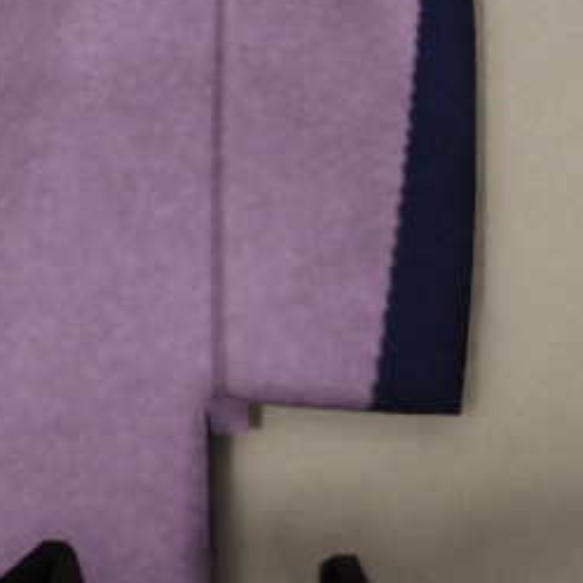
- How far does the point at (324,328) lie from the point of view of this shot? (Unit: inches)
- 4.3 inches.
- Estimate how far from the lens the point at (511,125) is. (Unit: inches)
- 4.8 inches.
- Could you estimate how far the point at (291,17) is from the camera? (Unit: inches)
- 4.7 inches.
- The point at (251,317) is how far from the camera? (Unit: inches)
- 4.3 inches.
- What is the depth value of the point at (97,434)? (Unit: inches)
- 4.1 inches.
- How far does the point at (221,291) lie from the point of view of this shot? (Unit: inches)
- 4.3 inches.
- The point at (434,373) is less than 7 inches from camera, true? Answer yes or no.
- Yes.
